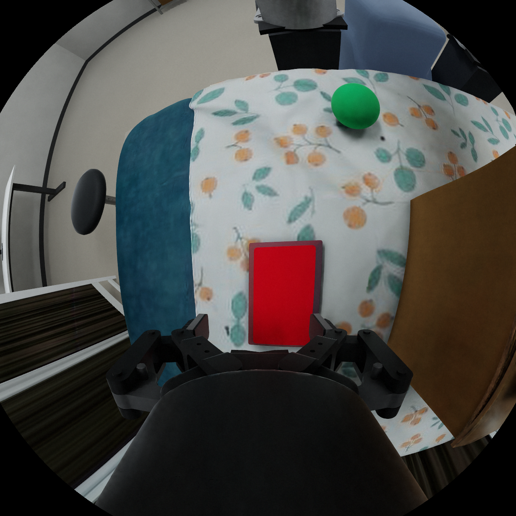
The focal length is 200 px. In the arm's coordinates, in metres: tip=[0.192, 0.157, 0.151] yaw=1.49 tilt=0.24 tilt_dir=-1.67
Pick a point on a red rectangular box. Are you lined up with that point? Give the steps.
Red rectangular box: at (277, 323)
Going straight down, the gripper lands at: (272, 303)
Error right in the picture ≈ 0.007 m
Error up in the picture ≈ -0.025 m
Picture right, in the arm's axes = (cos(yaw), sin(yaw)) = (cos(1.49), sin(1.49)) = (0.081, 0.997)
Picture up, in the arm's axes = (-sin(yaw), cos(yaw)) = (-0.997, 0.081)
Move = error right × picture right + error up × picture up = 0.007 × (0.081, 0.997) + (-0.025) × (-0.997, 0.081) = (0.025, 0.005) m
Goal = tip + move = (0.192, 0.157) + (0.025, 0.005) = (0.217, 0.162) m
Distance to move = √(0.025² + 0.005²) = 0.025 m
Lined up (within 0.02 m)? 0.025 ≥ 0.02, so no
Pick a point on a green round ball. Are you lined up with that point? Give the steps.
Green round ball: at (355, 114)
Going straight down, the gripper lands at: (272, 303)
Error right in the picture ≈ 0.100 m
Error up in the picture ≈ 0.211 m
Picture right, in the arm's axes = (cos(yaw), sin(yaw)) = (cos(1.49), sin(1.49)) = (0.081, 0.997)
Picture up, in the arm's axes = (-sin(yaw), cos(yaw)) = (-0.997, 0.081)
Move = error right × picture right + error up × picture up = 0.100 × (0.081, 0.997) + 0.211 × (-0.997, 0.081) = (-0.202, 0.117) m
Goal = tip + move = (0.192, 0.157) + (-0.202, 0.117) = (-0.010, 0.274) m
Distance to move = √((-0.202)² + 0.117²) = 0.233 m
Lined up (within 0.02 m)? 0.233 ≥ 0.02, so no
